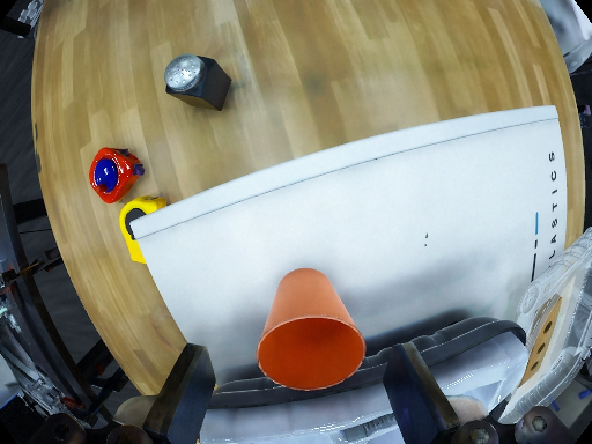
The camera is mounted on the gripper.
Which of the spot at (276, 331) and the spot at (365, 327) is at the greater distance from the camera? The spot at (365, 327)
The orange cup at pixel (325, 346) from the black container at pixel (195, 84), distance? Around 18.9 centimeters
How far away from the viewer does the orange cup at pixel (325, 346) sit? Around 10.7 centimeters
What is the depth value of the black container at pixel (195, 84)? Around 15.1 centimeters
